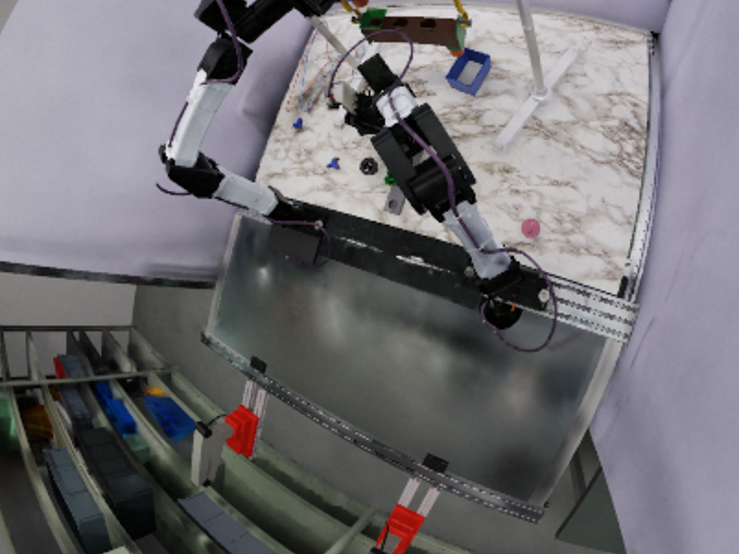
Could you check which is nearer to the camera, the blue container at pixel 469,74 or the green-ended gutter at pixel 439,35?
The green-ended gutter.
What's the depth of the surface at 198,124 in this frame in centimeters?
51.9 cm.
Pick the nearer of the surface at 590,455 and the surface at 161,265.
The surface at 161,265.
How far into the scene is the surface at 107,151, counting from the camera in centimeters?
67.3 cm.
